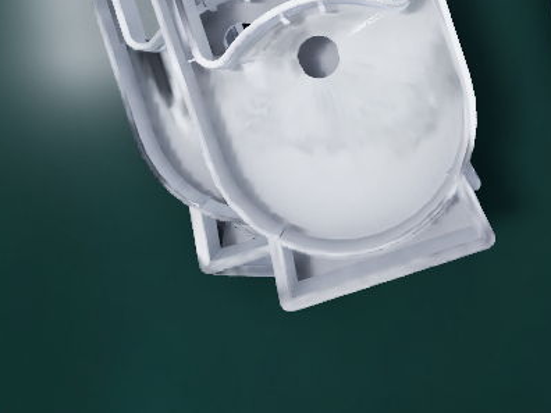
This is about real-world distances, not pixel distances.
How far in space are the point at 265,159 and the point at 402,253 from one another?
40 mm

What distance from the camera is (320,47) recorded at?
8.52 inches

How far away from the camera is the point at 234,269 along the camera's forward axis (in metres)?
0.228

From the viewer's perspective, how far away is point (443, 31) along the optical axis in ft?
0.628

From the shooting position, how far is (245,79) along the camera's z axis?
202 millimetres

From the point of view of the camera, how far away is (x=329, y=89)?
200mm

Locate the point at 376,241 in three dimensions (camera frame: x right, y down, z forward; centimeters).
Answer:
(2.3, 0.8, 19.3)

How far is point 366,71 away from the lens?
0.650ft

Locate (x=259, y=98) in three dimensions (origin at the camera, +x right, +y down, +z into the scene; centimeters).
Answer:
(-0.4, -2.6, 20.2)

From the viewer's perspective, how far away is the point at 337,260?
0.207 meters

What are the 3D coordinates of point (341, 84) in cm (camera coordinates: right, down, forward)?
(1.6, -2.9, 19.9)

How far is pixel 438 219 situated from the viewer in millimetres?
203

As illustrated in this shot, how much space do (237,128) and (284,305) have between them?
0.143 feet

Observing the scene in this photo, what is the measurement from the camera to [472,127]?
0.599 ft
